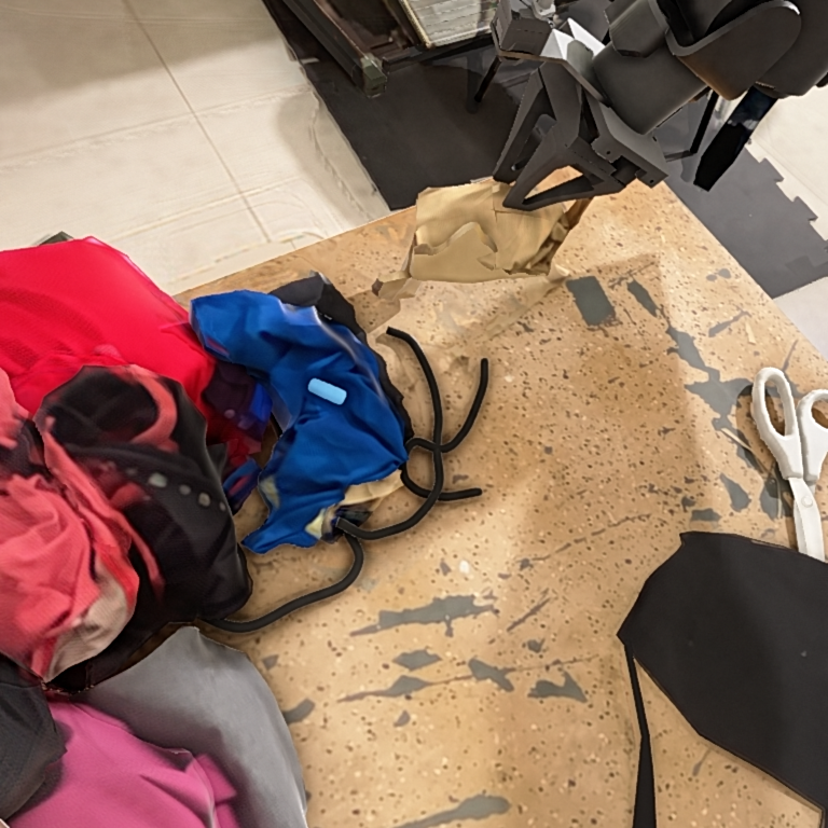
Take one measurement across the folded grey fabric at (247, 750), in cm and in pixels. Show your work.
True span ≈ 12.1 cm
Opposite edges: (139, 662), (306, 799)
Span in the image = √((306 - 139)² + (799 - 662)²) = 216 px
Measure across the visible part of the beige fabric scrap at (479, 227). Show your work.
True span ≈ 7.2 cm
Opposite edges: (472, 183), (488, 281)
Span in the image = √((488 - 472)² + (281 - 183)²) = 99 px
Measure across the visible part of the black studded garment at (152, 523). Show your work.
True span ≈ 14.9 cm
Opposite edges: (142, 367), (159, 630)
Span in the image = √((159 - 142)² + (630 - 367)²) = 264 px
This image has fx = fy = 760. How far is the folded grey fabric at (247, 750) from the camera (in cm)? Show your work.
Distance = focal length × true span / span in the image = 760 × 12.1 / 216 = 42.6 cm
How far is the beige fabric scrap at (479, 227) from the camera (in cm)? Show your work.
Distance = focal length × true span / span in the image = 760 × 7.2 / 99 = 55.3 cm
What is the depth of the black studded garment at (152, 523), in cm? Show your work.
Distance = focal length × true span / span in the image = 760 × 14.9 / 264 = 42.9 cm
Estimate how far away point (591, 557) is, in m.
0.534
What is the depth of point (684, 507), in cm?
56.6
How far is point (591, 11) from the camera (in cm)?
215.1
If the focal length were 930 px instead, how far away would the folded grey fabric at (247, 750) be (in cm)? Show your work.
Distance = focal length × true span / span in the image = 930 × 12.1 / 216 = 52.1 cm
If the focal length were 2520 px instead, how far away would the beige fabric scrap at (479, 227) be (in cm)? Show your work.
Distance = focal length × true span / span in the image = 2520 × 7.2 / 99 = 183.3 cm
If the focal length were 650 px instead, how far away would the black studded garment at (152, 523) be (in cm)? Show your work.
Distance = focal length × true span / span in the image = 650 × 14.9 / 264 = 36.7 cm
